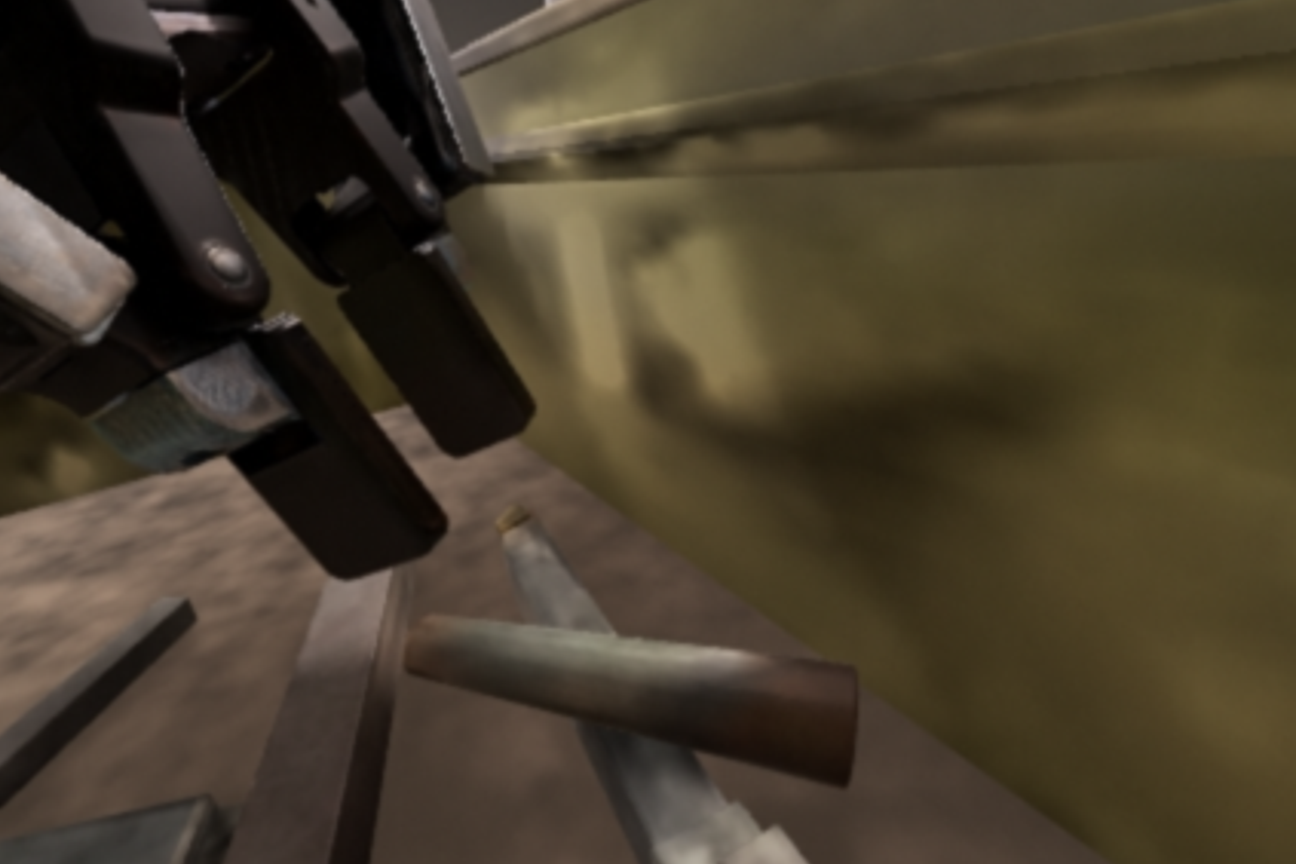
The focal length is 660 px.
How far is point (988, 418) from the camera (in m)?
0.120
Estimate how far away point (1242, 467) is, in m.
0.090
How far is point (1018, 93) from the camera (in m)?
0.095
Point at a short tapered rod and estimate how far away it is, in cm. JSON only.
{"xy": [770, 727], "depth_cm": 12.0}
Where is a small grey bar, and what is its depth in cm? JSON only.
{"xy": [53, 721], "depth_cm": 17.8}
